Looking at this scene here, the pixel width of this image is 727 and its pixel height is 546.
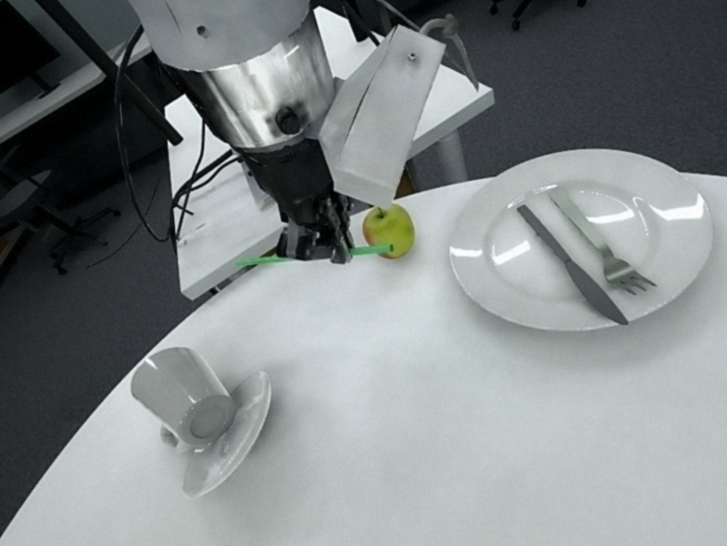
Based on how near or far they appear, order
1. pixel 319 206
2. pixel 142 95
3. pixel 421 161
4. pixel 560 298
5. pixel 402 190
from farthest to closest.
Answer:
pixel 421 161
pixel 142 95
pixel 402 190
pixel 560 298
pixel 319 206

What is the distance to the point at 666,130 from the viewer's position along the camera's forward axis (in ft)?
4.41

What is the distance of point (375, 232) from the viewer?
459 millimetres

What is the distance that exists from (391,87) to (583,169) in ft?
1.02

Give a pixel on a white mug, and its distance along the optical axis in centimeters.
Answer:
[203,409], 39.8 centimeters

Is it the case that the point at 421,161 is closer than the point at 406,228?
No

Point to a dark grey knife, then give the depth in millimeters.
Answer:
(599, 295), 314 millimeters

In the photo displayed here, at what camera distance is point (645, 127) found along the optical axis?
1398 mm

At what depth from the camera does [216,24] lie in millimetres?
185

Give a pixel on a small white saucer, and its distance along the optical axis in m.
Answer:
(253, 395), 0.440 m

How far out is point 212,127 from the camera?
0.24 m

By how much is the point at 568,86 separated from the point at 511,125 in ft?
1.12

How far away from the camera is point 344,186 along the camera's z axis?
215 millimetres

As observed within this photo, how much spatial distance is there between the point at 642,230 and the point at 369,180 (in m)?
0.33

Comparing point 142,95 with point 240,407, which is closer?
point 240,407

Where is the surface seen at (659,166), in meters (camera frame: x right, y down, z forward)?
(0.323, -0.114, 0.372)

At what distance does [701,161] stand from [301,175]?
1.58 m

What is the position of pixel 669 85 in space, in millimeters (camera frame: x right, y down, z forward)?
(1303, -784, 1480)

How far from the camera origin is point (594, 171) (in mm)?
416

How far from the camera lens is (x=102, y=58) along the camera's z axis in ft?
2.97
